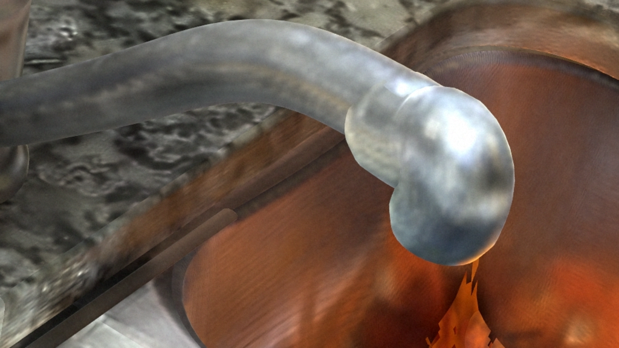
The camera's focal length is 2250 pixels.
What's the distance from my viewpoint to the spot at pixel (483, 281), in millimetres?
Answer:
The camera is separated from the spot at pixel (483, 281) by 919 millimeters.
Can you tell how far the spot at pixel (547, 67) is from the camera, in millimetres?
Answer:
The spot at pixel (547, 67) appears at a camera distance of 867 millimeters.
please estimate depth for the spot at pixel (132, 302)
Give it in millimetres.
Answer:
Measured from the camera, the spot at pixel (132, 302) is 697 millimeters away.
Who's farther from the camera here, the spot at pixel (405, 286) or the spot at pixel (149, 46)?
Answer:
Of the spot at pixel (405, 286) and the spot at pixel (149, 46), the camera is farther from the spot at pixel (405, 286).
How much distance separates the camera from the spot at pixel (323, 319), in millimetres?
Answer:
The camera sees the spot at pixel (323, 319) at a depth of 857 millimeters.
